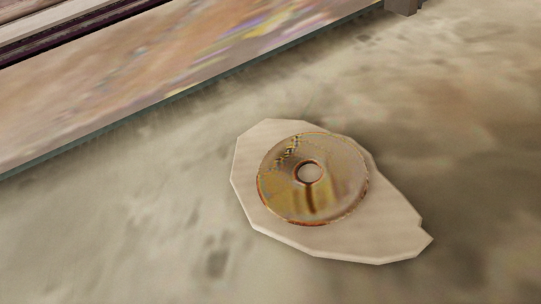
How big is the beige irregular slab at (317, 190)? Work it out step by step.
True size: about 12.1 cm
Endpoints: (233, 160), (424, 230)
Size in pixels = sqrt((424 - 233)^2 + (230 - 160)^2) = 203 px
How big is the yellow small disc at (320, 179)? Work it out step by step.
True size: about 7.0 cm
Endpoints: (256, 179), (369, 179)
Size in pixels = 369 - 256 = 113 px
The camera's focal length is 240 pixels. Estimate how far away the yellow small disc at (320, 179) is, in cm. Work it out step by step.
Depth = focal length * true size / size in pixels = 240 * 7.0 / 113 = 14.9 cm
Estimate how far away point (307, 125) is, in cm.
18.0
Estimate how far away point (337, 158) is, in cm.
15.3
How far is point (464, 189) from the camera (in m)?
0.135
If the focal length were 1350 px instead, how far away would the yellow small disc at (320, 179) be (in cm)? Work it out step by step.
Depth = focal length * true size / size in pixels = 1350 * 7.0 / 113 = 83.6 cm
